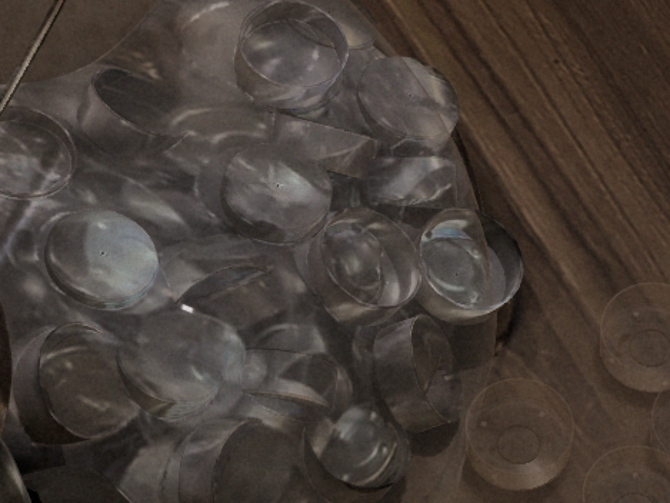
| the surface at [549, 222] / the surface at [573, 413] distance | 8 cm. |
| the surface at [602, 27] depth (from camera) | 103 cm. |
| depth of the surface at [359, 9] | 99 cm. |
